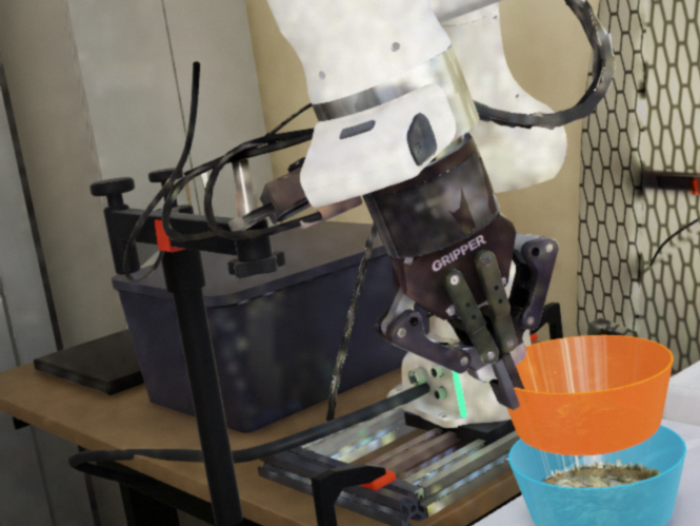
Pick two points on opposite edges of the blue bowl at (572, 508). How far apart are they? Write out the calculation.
Physical span: about 10.1 cm
Opposite edges: (523, 496), (679, 480)
Apparent span = sqrt((679 - 523)^2 + (496 - 480)^2) = 157 px
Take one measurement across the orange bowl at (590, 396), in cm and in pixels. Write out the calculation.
Physical span: about 9.6 cm
Opposite edges: (515, 395), (666, 395)
Apparent span = 666 - 515 = 151 px
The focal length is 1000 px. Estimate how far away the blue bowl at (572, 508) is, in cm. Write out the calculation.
Distance = focal length * physical span / apparent span = 1000 * 10.1 / 157 = 64.3 cm
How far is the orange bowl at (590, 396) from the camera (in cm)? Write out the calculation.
Distance = focal length * physical span / apparent span = 1000 * 9.6 / 151 = 63.6 cm
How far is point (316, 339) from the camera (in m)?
1.522
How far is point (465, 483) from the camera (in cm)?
117.9
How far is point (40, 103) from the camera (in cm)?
223.9
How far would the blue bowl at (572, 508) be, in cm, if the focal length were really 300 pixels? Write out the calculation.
Distance = focal length * physical span / apparent span = 300 * 10.1 / 157 = 19.3 cm
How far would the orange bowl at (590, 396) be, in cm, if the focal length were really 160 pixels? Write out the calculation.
Distance = focal length * physical span / apparent span = 160 * 9.6 / 151 = 10.2 cm
